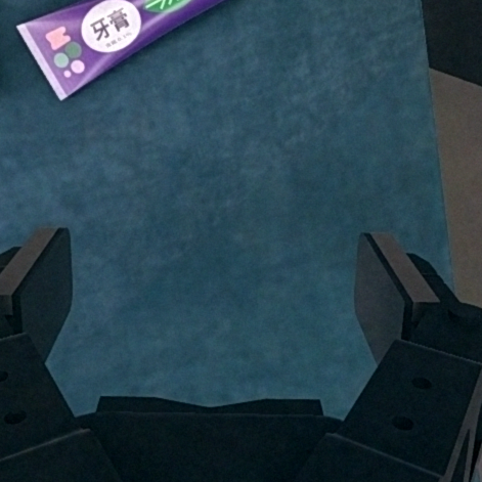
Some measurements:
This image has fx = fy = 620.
Give the lateral move that would center the gripper on point (212,232). I need it in cm.
left by 0.4

Tell me how far into the scene point (212,232) sits, measured from the camera. I need it in cm. Leave out the unit.
42.9

